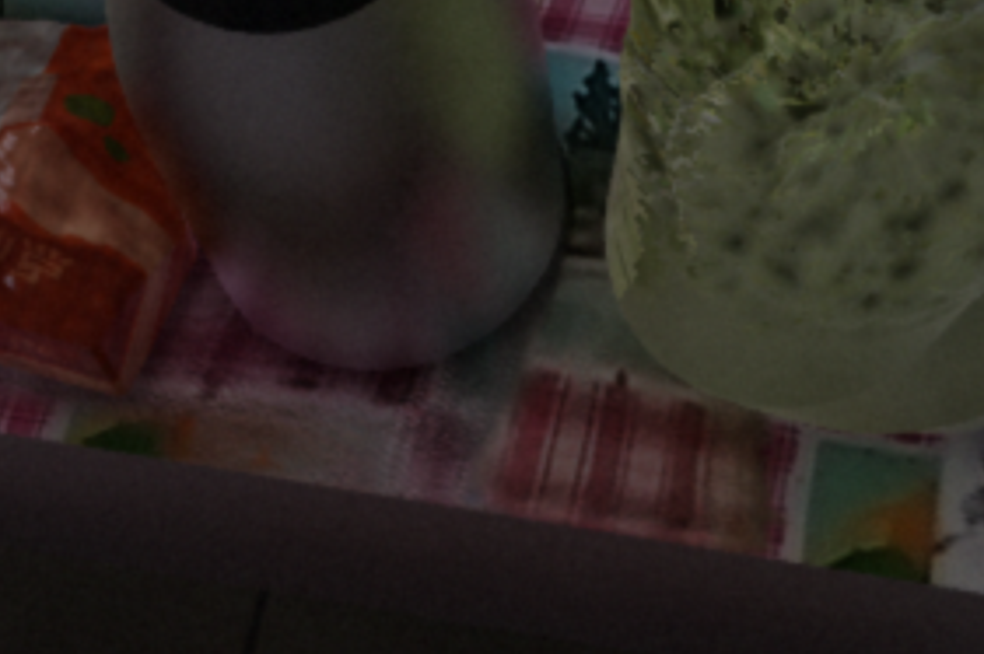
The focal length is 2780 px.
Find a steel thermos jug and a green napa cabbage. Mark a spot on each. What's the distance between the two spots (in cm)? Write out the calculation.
Steel thermos jug: pixel (414, 50), depth: about 78.7 cm
Green napa cabbage: pixel (866, 22), depth: about 75.1 cm
Gap across the image: about 12.6 cm
Depth gap = 78.7 - 75.1 = 3.6 cm
Total distance = sqrt(gap across the image^2 + depth gap^2) = sqrt(12.6^2 + 3.6^2) = 13.1 cm
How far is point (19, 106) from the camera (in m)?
0.965
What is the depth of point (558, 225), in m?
0.958
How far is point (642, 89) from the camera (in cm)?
77.9
